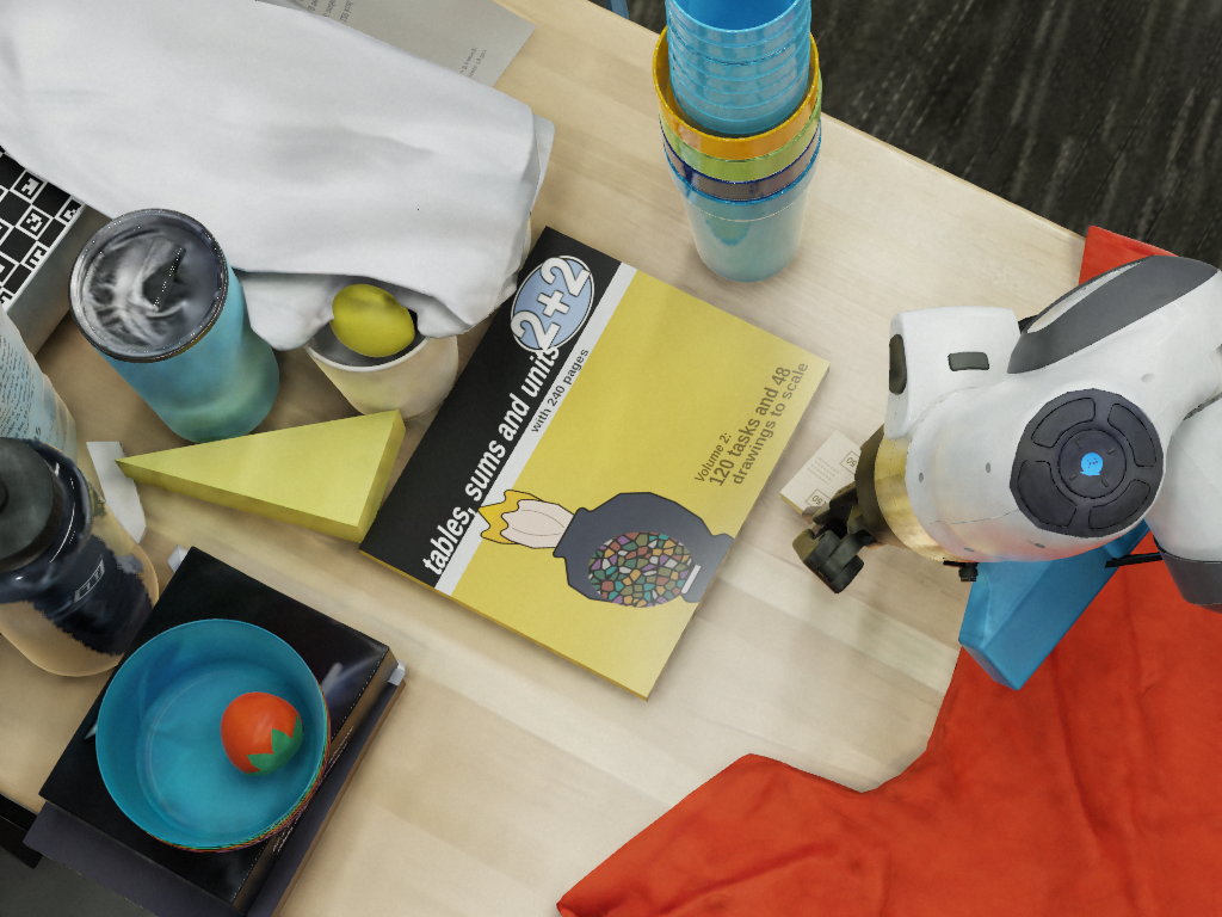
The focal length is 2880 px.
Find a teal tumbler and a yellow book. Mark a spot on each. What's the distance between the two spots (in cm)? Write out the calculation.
Teal tumbler: at (209, 377), depth ≈ 159.9 cm
Yellow book: at (613, 551), depth ≈ 166.4 cm
Difference in the image plane ≈ 24.6 cm
Depth difference = 166.4 - 159.9 = 6.5 cm
Total distance = sqrt(difference in the image plane^2 + depth difference^2) = sqrt(24.6^2 + 6.5^2) = 25.4 cm
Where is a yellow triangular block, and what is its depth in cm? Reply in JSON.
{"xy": [276, 474], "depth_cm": 166.7}
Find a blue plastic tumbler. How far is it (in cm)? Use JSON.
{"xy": [764, 252], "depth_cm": 167.1}
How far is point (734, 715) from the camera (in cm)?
164.1
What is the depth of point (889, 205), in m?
1.733
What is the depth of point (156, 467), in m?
1.674
